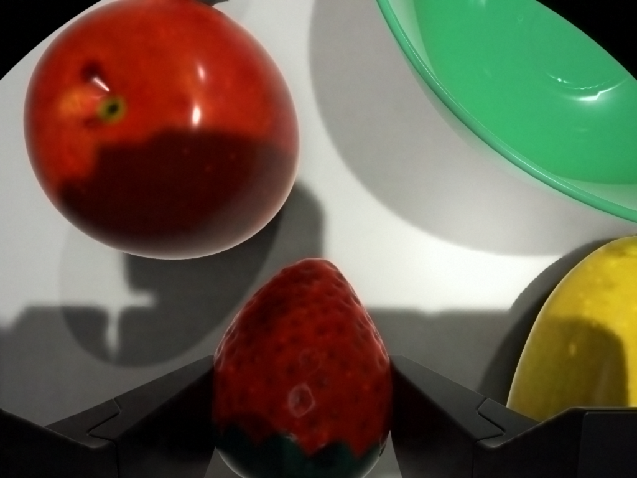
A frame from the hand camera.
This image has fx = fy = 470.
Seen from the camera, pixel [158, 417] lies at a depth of 8 cm.
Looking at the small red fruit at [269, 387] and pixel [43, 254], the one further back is pixel [43, 254].
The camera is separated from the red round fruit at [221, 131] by 11 cm.
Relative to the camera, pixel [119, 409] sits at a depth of 8 cm.
